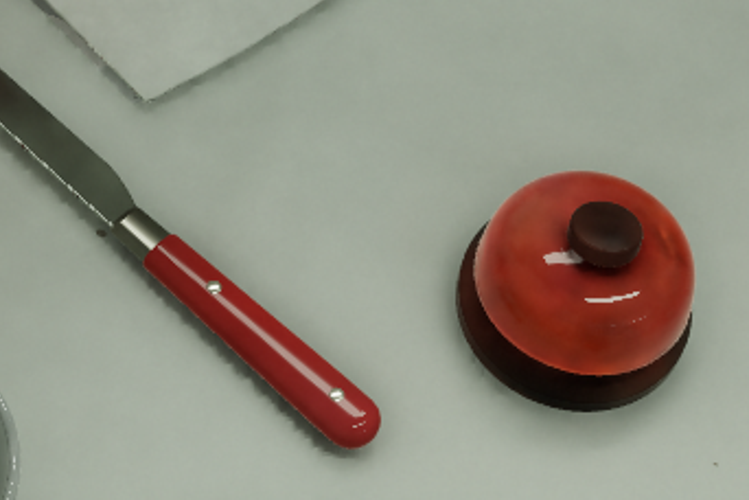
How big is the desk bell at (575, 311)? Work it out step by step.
True size: about 7.1 cm
Edge pixels: (575, 171), (575, 411)
Apparent size = 411 - 171 = 240 px
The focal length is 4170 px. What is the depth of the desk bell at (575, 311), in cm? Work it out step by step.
Distance = focal length * true size / apparent size = 4170 * 7.1 / 240 = 123.4 cm
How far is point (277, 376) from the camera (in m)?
1.215
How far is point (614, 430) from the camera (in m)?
1.235
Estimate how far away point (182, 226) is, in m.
1.248
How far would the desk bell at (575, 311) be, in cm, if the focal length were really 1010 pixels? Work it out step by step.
Distance = focal length * true size / apparent size = 1010 * 7.1 / 240 = 29.9 cm
